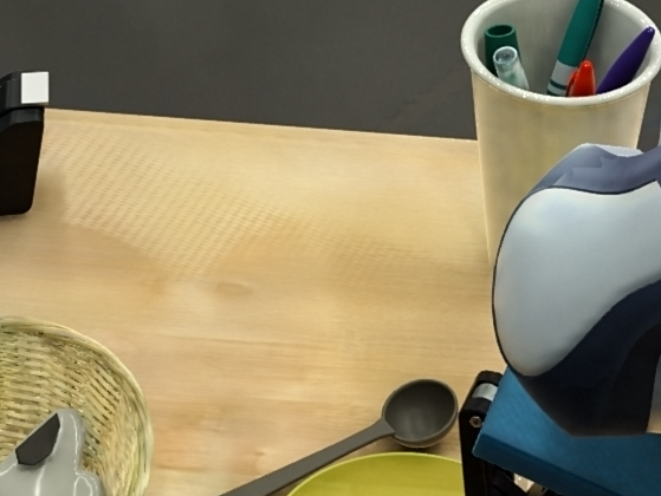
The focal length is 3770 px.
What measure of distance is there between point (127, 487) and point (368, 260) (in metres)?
0.235

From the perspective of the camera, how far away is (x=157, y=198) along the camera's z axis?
1849 millimetres

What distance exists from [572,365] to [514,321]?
1.23 inches

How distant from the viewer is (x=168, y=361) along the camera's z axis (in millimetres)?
1756

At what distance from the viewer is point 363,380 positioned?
174.8 centimetres

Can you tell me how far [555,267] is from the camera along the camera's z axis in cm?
127.3

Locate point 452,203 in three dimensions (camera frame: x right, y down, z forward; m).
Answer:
(0.060, -0.022, 1.849)

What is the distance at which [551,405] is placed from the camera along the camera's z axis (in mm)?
1293

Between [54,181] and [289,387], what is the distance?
19.1 centimetres

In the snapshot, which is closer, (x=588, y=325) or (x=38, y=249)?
(x=588, y=325)

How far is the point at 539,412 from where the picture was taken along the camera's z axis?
140.2 centimetres

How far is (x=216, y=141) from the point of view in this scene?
188.5 cm

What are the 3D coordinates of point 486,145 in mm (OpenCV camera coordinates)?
(72, -47, 1747)

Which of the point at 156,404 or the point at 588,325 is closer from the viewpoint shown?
the point at 588,325

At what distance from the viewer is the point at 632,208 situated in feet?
4.088

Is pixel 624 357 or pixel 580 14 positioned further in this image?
pixel 580 14

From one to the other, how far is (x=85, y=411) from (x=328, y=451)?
11.0 centimetres
